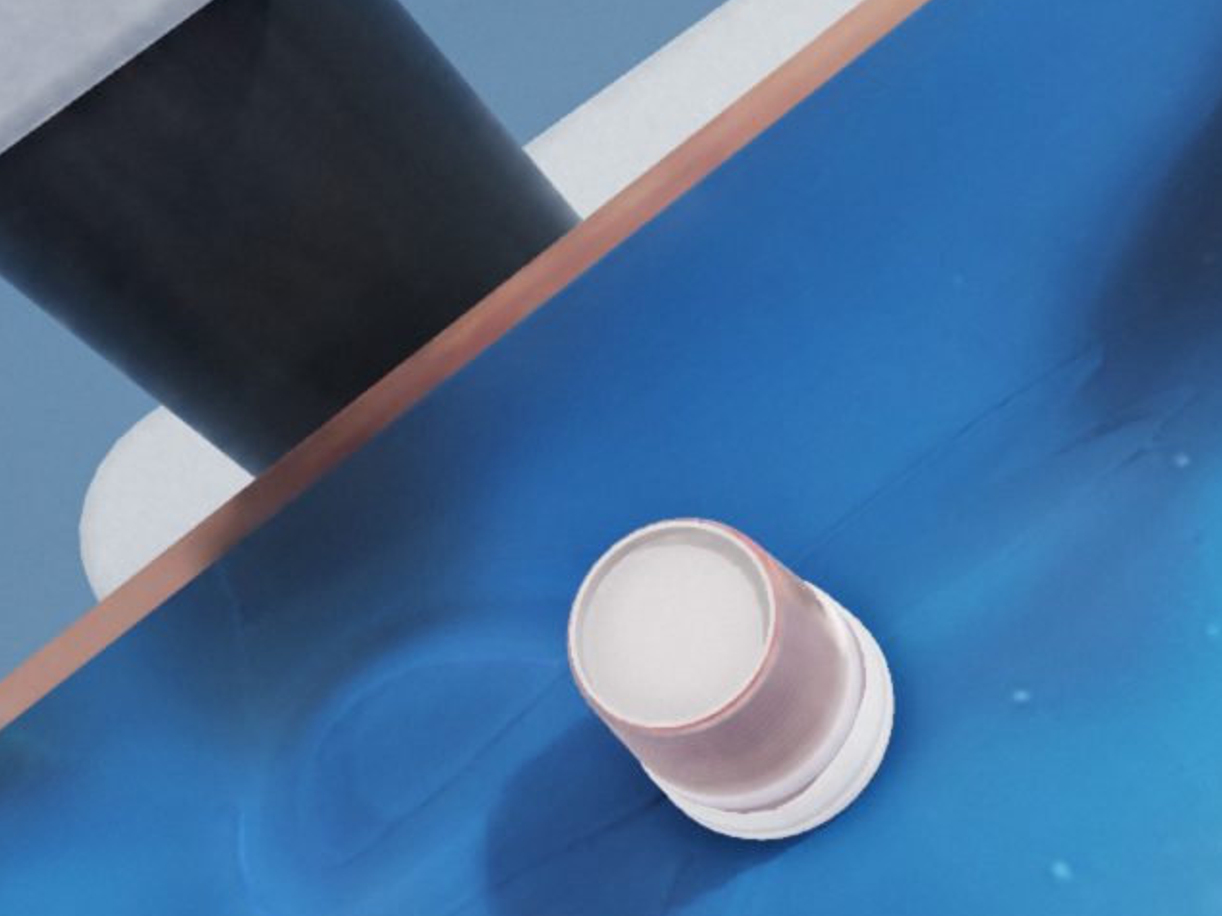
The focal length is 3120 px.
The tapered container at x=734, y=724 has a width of 2.2 inches.
